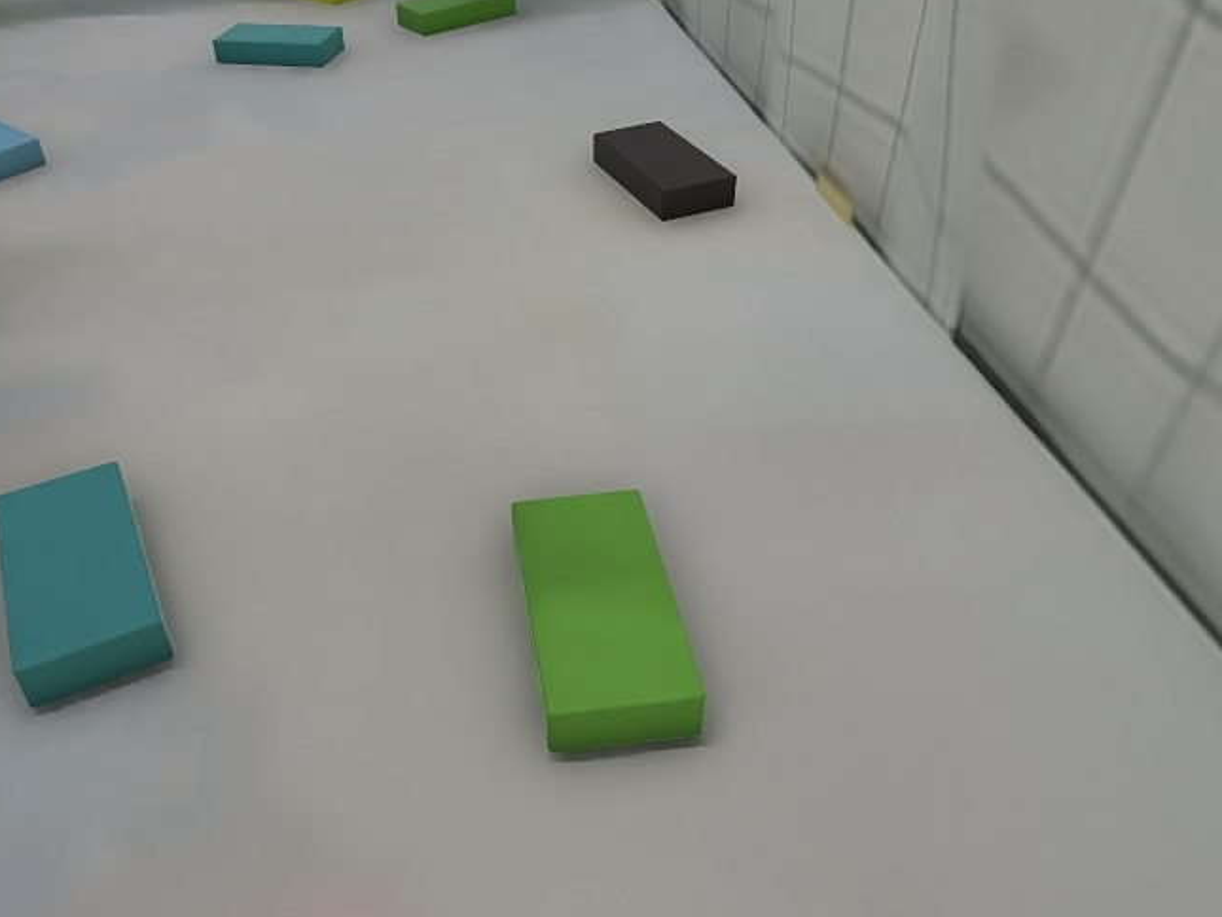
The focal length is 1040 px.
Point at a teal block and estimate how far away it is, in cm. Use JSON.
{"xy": [46, 544], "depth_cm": 24.3}
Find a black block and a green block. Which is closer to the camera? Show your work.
Black block: pixel (660, 184), depth ~ 38.2 cm
Green block: pixel (575, 573), depth ~ 22.7 cm
Depths: 22.7 < 38.2
Answer: green block
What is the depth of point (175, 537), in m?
0.262
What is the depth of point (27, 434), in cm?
30.0
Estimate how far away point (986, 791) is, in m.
0.194
